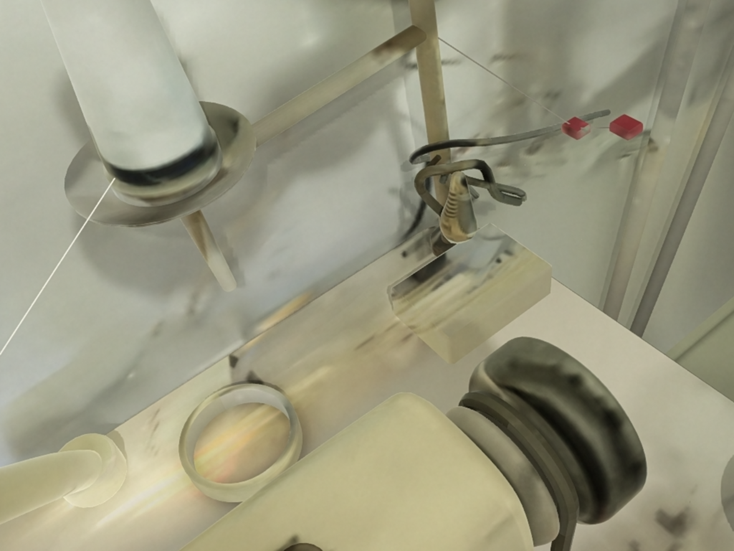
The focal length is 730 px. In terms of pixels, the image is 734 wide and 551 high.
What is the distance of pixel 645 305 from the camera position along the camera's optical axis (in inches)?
45.61

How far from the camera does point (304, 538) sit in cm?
29.3

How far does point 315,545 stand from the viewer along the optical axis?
290 mm

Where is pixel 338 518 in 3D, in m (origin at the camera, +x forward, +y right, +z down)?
(0.297, -0.011, 0.098)

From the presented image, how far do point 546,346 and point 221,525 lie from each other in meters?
0.169

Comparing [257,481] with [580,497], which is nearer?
[580,497]

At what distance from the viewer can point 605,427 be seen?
327 millimetres

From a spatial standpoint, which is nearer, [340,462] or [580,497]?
[340,462]

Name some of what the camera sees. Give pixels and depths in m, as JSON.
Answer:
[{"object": "cream ring", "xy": [231, 393], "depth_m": 0.591}]

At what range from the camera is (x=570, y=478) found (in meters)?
0.337

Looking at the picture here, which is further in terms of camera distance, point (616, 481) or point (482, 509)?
point (616, 481)

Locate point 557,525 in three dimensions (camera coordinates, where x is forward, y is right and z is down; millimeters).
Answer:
(333, 86, 113)

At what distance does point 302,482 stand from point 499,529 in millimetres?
84

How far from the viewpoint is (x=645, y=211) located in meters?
0.950

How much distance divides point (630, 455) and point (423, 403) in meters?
0.096

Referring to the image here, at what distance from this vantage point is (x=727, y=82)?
934mm

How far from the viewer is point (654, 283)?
1.130 metres

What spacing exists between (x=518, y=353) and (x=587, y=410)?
44mm
